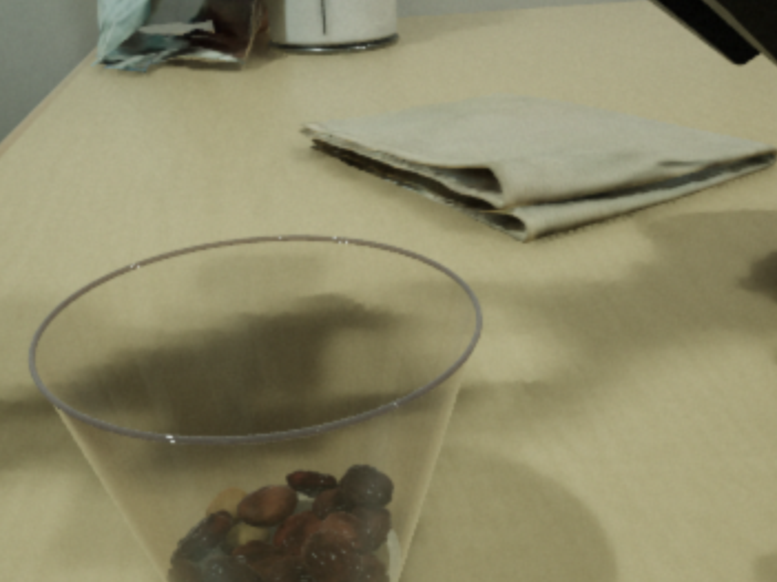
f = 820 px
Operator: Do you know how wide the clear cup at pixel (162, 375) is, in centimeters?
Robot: 8 centimetres.
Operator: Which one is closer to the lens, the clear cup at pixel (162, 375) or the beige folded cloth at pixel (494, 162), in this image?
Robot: The clear cup.
